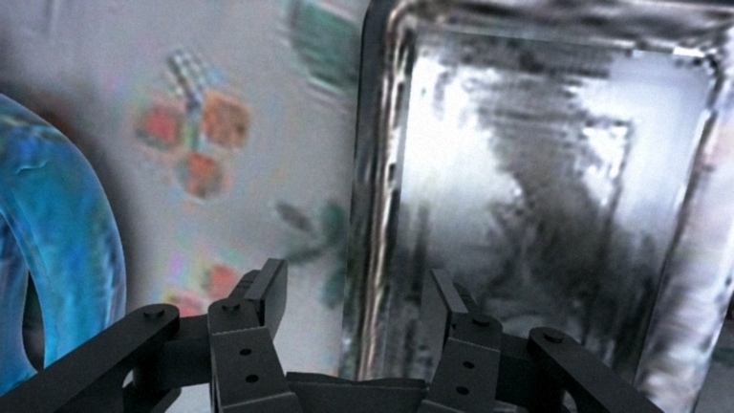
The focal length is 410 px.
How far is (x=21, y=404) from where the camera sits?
0.239 feet

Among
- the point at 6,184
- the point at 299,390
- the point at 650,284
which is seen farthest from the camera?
the point at 650,284

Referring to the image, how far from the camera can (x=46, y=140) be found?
0.533 feet

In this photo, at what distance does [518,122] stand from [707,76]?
87 mm

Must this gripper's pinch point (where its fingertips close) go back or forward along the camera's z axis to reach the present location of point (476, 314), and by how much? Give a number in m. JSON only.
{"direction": "back", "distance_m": 0.040}

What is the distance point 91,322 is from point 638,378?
27.2cm

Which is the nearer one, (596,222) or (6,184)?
(6,184)

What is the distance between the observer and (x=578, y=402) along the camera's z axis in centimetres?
9.2

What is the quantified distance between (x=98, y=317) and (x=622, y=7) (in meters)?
0.253

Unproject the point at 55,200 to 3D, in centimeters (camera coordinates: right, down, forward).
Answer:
(-11.8, -0.2, 15.5)

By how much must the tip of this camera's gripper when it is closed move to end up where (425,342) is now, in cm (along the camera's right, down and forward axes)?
(3.6, 4.0, 6.0)

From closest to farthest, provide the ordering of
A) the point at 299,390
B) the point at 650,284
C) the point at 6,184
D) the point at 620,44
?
the point at 299,390
the point at 6,184
the point at 620,44
the point at 650,284

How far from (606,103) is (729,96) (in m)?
0.055

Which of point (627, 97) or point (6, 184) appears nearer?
point (6, 184)

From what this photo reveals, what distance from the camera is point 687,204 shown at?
0.655 ft

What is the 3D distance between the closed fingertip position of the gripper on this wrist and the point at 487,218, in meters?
0.082

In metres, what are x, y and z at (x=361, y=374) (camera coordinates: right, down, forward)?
(-0.003, 0.086, 0.210)

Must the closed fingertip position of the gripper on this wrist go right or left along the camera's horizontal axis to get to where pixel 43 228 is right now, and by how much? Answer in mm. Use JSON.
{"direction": "left", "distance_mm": 115}

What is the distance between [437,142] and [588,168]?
7.4 centimetres

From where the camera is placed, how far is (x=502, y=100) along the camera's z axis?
0.616ft

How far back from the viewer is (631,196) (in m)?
0.199

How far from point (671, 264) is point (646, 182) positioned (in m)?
0.047

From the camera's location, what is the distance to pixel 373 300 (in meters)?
0.204

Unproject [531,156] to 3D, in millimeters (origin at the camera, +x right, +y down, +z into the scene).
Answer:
(78, -24, 194)

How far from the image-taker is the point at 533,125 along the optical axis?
0.625 feet

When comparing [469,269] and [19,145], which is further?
[469,269]

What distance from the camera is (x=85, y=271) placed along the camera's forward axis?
163mm
